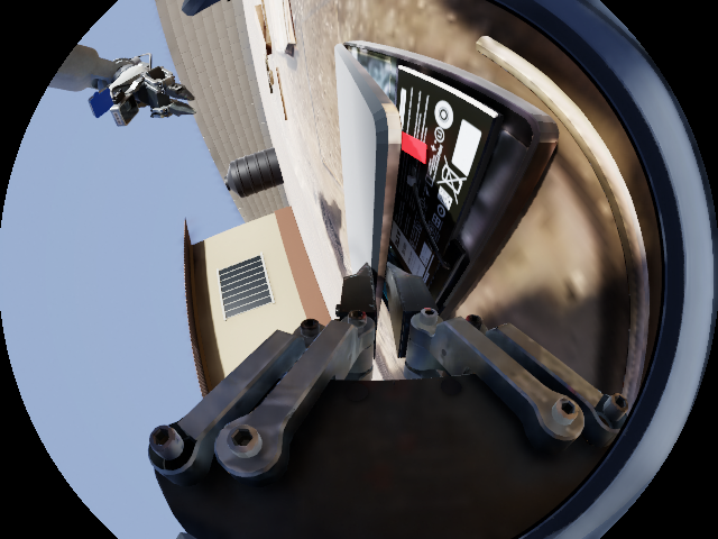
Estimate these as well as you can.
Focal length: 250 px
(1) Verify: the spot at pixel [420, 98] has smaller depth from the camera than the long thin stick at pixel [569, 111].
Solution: No.
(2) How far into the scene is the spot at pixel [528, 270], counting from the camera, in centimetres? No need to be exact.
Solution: 12 cm from the camera.
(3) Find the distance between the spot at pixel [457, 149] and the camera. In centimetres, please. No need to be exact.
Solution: It's roughly 11 cm from the lens.
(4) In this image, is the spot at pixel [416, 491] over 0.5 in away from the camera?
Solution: Yes.
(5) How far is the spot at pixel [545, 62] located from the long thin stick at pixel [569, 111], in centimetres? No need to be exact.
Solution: Straight line: 3 cm.
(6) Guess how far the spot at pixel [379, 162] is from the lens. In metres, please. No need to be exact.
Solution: 0.07 m.
